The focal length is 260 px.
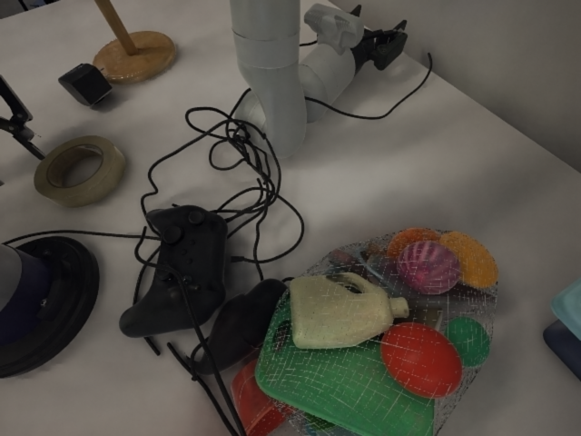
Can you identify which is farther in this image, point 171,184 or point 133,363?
point 171,184

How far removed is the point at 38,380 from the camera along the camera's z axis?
0.28 m

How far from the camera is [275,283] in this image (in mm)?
267

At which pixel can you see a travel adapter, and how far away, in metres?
(93, 88), 0.450 metres

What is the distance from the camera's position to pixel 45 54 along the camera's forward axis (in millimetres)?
573

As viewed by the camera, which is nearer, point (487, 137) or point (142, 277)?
point (142, 277)

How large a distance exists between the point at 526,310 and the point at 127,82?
0.69 metres

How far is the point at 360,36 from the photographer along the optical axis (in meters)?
0.36

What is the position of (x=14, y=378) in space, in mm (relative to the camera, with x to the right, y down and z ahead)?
(-293, 170, 279)

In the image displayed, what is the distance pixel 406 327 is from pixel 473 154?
30.1 cm

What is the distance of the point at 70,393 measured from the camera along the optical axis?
0.27 m

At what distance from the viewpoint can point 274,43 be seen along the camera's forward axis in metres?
0.26

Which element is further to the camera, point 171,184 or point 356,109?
point 356,109

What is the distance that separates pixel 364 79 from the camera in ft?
1.52

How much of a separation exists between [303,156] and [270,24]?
175mm

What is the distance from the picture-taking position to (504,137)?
384mm

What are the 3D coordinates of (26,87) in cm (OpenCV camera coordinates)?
(-52.1, -25.7, 52.0)

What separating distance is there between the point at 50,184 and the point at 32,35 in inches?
20.65

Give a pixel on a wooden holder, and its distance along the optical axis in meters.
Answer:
(122, 64), 0.511 meters
